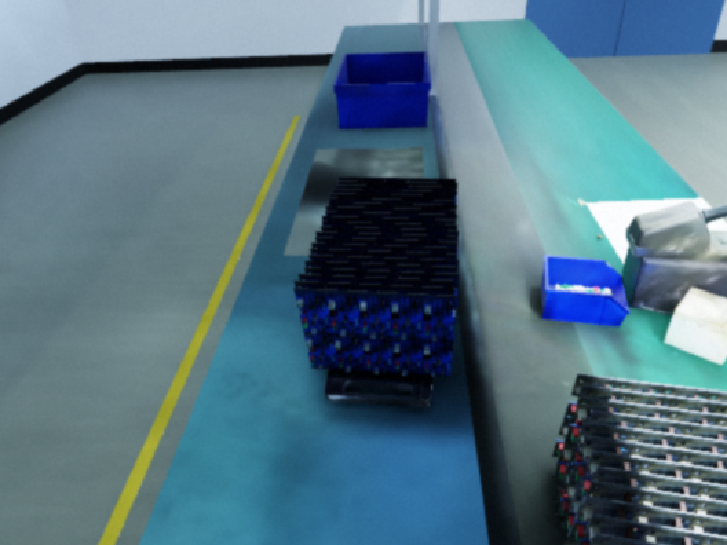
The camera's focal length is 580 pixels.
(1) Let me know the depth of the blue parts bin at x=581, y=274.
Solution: 99 cm
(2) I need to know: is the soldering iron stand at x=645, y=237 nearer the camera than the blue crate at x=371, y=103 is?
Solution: Yes
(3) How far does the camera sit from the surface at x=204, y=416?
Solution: 79 cm
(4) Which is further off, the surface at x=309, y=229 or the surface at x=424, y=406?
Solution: The surface at x=309, y=229
